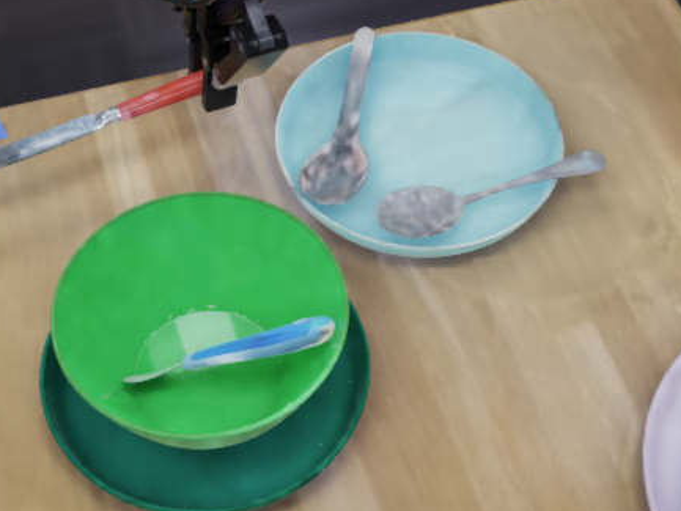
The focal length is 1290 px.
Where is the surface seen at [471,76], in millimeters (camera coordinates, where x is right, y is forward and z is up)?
(90, 883, 123)

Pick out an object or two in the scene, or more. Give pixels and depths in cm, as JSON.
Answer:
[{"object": "knife", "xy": [66, 129], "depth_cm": 79.0}, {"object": "silver spoon", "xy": [417, 208], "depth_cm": 81.3}]

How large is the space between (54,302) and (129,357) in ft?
0.237

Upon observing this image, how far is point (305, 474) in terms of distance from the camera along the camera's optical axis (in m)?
0.704

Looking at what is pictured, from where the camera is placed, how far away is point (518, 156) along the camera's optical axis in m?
0.843

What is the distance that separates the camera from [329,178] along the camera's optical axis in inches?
32.42

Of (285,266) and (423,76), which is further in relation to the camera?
(423,76)

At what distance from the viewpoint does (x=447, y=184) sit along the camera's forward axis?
0.827m

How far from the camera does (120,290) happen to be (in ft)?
2.405

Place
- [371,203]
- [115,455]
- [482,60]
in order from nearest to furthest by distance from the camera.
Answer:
[115,455] → [371,203] → [482,60]

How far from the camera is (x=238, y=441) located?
66.4 centimetres

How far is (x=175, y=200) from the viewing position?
0.727m

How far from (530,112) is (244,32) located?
232mm

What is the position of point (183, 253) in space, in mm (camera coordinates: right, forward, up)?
(-91, 747, 1)

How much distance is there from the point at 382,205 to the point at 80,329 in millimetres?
211

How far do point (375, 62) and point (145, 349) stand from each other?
272 mm

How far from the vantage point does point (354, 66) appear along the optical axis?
0.866 meters

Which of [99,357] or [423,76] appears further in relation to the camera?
[423,76]
